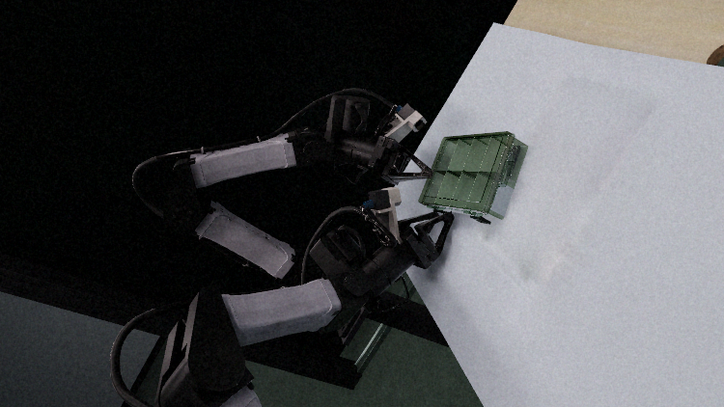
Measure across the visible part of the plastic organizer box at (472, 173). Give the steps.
True size ≈ 13.7 cm
Endpoints: (459, 212), (487, 133)
Apparent size = √((487 - 459)² + (212 - 133)²) = 84 px
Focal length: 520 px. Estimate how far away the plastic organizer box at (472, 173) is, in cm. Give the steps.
Depth = focal length · true size / apparent size = 520 · 13.7 / 84 = 84.8 cm
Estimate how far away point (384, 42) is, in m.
1.839
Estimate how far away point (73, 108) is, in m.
1.658
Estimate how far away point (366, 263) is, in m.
0.841
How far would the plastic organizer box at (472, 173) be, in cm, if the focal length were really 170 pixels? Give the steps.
Depth = focal length · true size / apparent size = 170 · 13.7 / 84 = 27.7 cm
